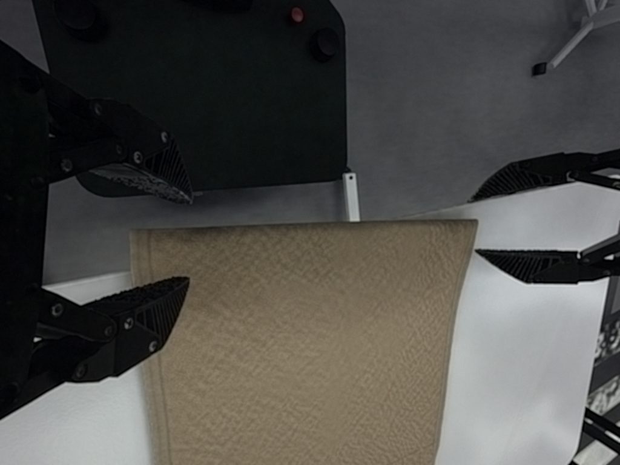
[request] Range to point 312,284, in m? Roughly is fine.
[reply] 0.26
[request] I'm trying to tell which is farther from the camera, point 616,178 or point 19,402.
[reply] point 616,178
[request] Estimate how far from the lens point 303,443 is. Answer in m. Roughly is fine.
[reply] 0.30
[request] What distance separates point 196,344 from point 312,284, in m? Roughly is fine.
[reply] 0.11
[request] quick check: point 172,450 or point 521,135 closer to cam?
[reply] point 172,450
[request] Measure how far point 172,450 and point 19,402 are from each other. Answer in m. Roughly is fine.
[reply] 0.21
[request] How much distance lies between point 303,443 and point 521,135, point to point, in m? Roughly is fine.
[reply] 1.81
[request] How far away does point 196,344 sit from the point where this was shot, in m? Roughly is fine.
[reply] 0.23
